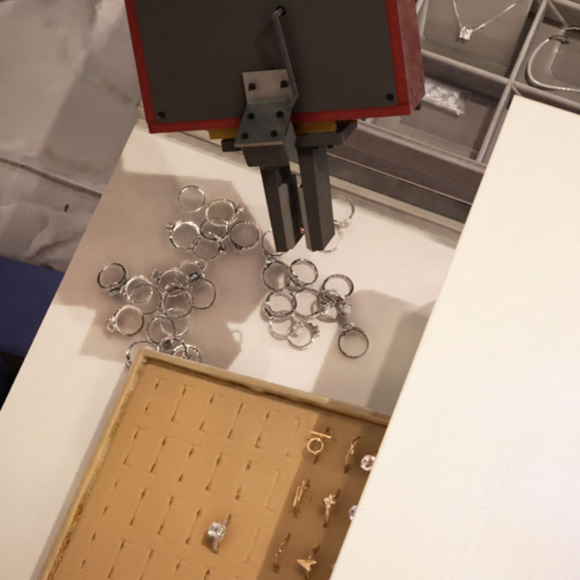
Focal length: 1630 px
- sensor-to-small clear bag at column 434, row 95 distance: 105.9 cm
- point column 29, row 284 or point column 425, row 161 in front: Point column 425, row 161
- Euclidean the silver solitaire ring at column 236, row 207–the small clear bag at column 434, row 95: 15.1 cm
